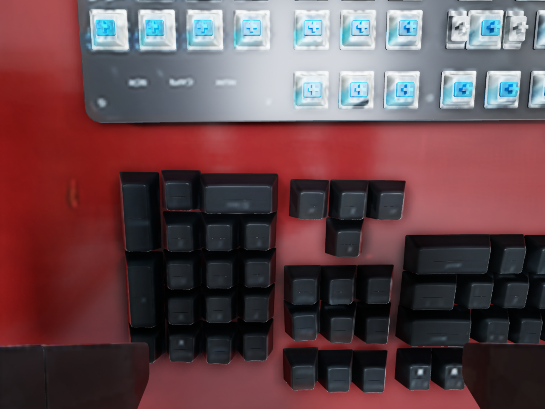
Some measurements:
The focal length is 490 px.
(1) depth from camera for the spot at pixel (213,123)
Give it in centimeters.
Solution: 22.4 cm.
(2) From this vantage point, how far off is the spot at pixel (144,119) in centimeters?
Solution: 20.4 cm.
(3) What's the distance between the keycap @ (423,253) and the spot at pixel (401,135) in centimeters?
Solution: 5.7 cm.
